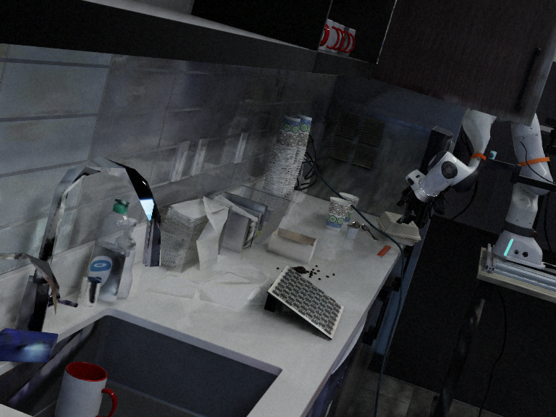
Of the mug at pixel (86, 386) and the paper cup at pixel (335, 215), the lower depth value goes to the mug.
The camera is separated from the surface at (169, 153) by 2.36 meters.
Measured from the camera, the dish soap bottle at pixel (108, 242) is 1.96 meters away.
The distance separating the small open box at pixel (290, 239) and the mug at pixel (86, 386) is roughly 1.18 meters.
